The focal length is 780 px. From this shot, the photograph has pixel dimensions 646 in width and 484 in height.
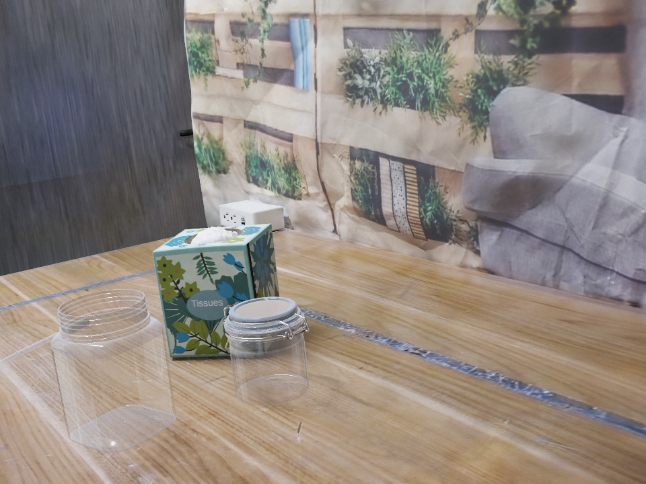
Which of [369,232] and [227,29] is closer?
[369,232]

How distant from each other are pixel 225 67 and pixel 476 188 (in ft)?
2.313

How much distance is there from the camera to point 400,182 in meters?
1.210

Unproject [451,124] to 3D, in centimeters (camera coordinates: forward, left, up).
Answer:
(108.2, -17.8, 16.3)

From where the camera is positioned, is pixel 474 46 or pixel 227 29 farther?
pixel 227 29

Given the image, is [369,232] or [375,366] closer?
[375,366]

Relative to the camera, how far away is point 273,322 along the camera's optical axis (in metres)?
0.751

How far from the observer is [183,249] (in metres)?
0.874

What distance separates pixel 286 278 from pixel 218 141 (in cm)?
55.2

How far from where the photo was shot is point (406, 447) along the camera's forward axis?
663mm

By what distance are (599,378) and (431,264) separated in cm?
46.4

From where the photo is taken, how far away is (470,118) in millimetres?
1050

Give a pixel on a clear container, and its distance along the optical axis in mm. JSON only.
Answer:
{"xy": [258, 374], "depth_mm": 759}

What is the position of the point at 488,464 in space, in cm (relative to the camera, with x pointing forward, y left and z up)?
(62.4, -13.2, -17.8)

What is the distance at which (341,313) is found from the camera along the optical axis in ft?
3.330

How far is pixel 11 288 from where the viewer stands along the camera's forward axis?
4.252ft

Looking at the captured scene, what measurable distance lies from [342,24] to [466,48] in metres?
0.271

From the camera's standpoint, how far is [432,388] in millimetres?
770
